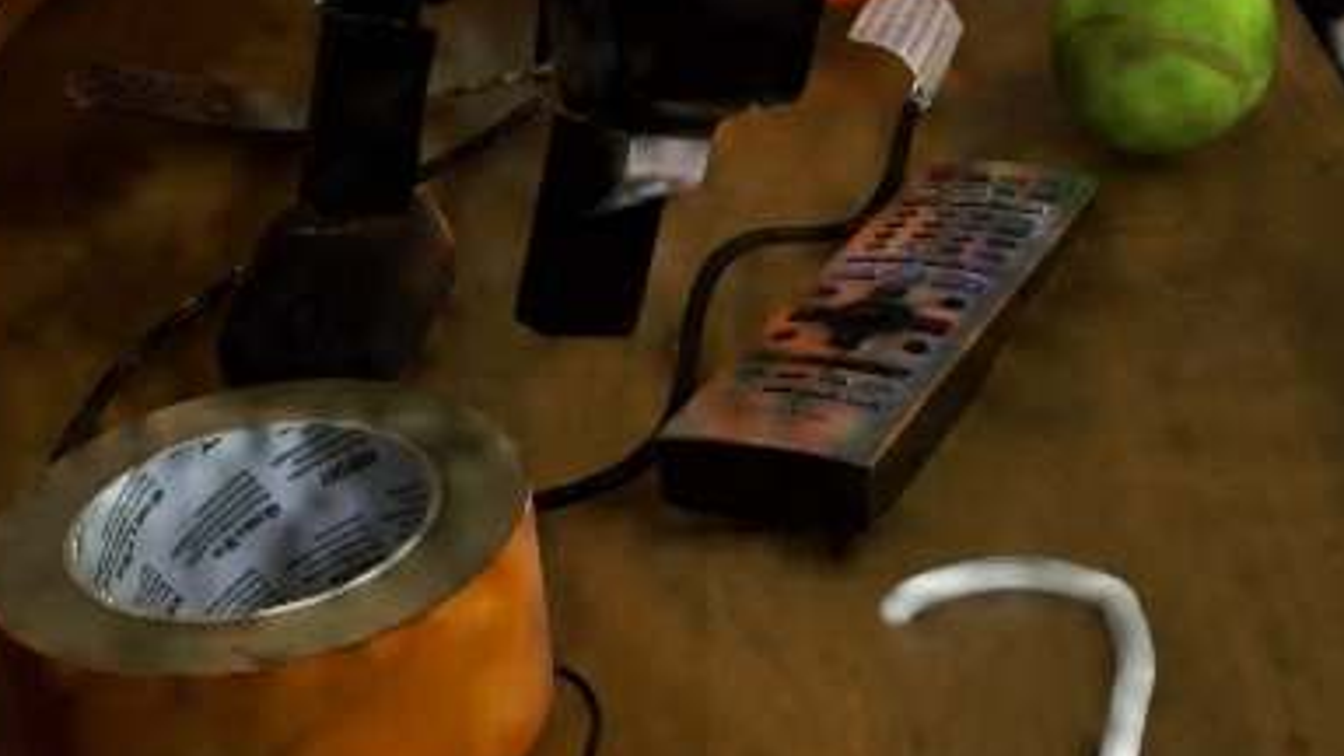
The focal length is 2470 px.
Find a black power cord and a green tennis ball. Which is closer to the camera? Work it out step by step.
Black power cord: pixel (932, 29), depth ≈ 77.7 cm
Green tennis ball: pixel (1139, 19), depth ≈ 67.6 cm
Compare the depths: 67.6 < 77.7
Answer: green tennis ball
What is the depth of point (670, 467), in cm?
55.9
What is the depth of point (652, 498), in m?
0.59
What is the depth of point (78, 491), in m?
0.53
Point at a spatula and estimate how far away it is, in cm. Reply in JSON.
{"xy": [173, 89], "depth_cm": 83.2}
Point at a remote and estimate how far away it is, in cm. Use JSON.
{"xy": [785, 414], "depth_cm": 55.5}
